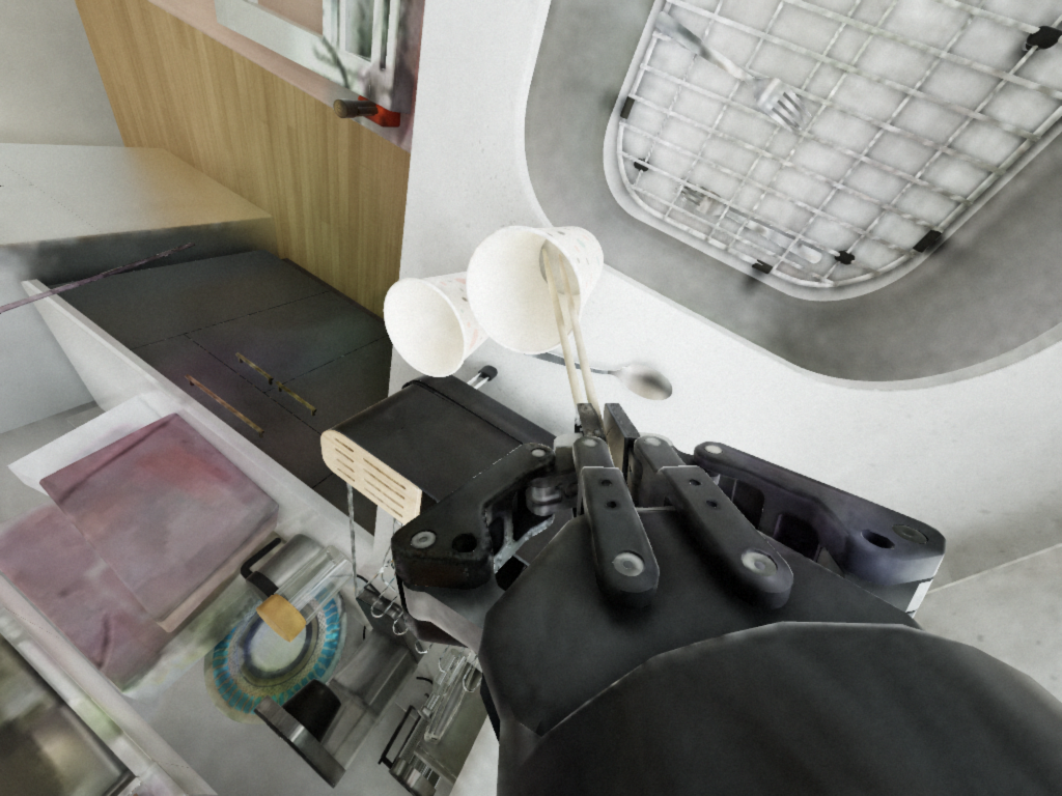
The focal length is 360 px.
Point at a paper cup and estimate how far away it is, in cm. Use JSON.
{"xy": [428, 314], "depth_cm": 36.5}
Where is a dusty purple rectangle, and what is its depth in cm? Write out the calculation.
Pixel: (184, 524)
Edges: (102, 447), (229, 574)
Span in the image = sqrt((229 - 102)**2 + (574 - 447)**2) = 180 px
Physical span ~ 47.5 cm
Depth = focal length * physical span / span in the image = 360 * 47.5 / 180 = 95.0 cm
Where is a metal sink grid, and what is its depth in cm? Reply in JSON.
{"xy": [1035, 37], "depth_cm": 29.4}
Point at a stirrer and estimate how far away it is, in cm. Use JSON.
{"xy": [571, 307], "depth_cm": 24.3}
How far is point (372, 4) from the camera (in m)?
0.472
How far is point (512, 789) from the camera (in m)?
0.044
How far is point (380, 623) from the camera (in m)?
1.086
